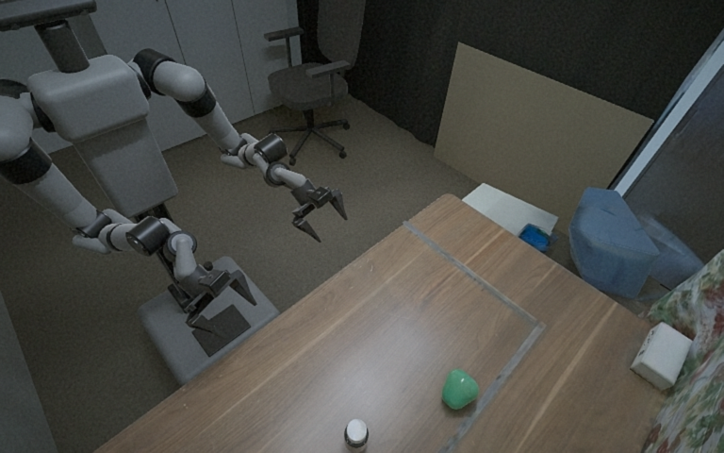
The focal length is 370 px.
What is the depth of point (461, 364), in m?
0.86
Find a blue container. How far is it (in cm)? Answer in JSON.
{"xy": [617, 244], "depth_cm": 168.8}
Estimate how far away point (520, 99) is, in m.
2.08
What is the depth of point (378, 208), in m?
2.41
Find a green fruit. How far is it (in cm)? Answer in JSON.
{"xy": [465, 386], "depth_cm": 76.0}
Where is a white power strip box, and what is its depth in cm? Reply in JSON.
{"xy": [672, 345], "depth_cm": 85.9}
